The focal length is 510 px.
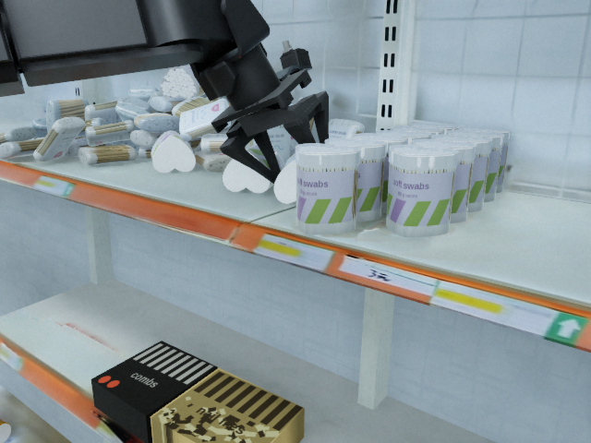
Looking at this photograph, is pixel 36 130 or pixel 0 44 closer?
pixel 0 44

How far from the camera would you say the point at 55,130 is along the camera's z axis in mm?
758

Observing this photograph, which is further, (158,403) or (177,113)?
(177,113)

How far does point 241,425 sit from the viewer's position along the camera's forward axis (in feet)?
2.227

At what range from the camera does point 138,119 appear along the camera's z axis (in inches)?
30.87

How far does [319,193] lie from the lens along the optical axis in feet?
1.487

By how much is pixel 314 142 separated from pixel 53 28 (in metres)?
0.251

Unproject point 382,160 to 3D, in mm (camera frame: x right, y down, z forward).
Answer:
(85, -60, 499)

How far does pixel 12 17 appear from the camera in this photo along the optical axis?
386 mm

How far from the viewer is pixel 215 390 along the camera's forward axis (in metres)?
0.751

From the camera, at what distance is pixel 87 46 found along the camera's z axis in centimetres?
40.6

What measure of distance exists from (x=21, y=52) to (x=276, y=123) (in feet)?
0.733

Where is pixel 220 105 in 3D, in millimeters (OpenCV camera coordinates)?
(-111, -170, 749)

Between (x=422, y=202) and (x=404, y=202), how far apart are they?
0.050 ft

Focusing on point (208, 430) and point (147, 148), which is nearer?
point (208, 430)

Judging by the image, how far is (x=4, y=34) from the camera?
14.69 inches

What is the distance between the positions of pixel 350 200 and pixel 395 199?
0.134ft
